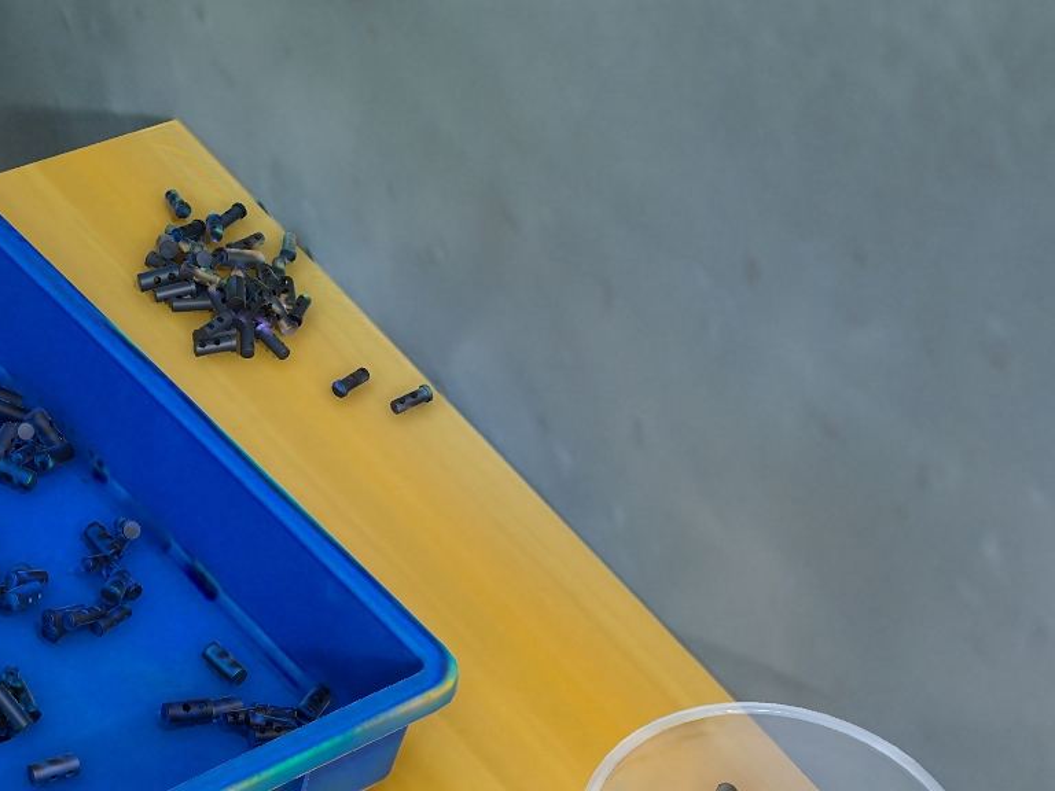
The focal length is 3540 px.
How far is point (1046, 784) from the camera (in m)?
1.224
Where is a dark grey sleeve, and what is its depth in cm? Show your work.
Location: (54, 765)
Opposite edges: (27, 776), (79, 762)
Size in pixels = sqrt((79 - 27)^2 + (776 - 762)^2) = 54 px
Actual size: about 2.0 cm
Depth = focal length * actual size / size in pixels = 3540 * 2.0 / 54 = 131.1 cm
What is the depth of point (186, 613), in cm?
138.0
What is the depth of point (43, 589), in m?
1.374
